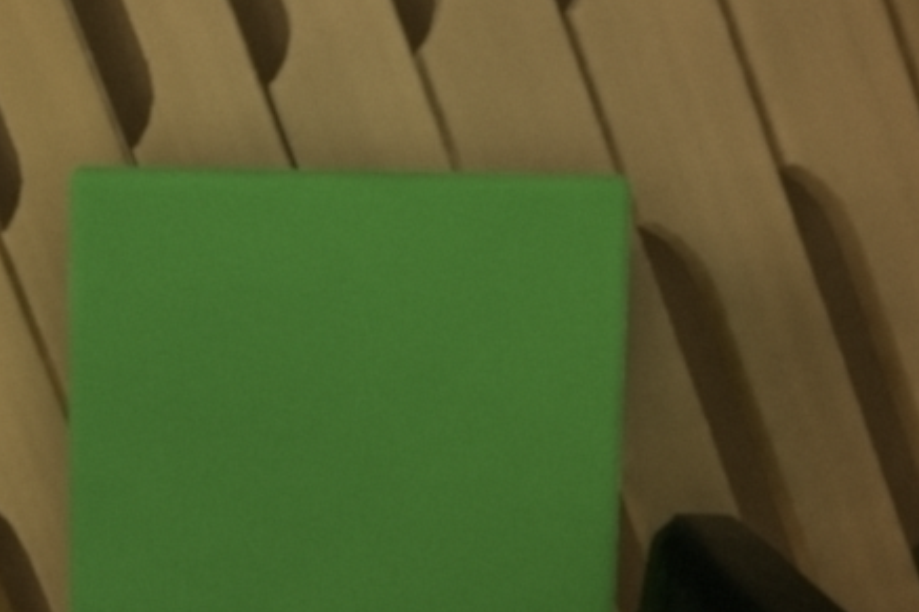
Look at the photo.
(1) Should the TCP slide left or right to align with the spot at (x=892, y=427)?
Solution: For the spot at (x=892, y=427), it's right.
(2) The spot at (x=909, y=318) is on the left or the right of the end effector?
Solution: Should be right.
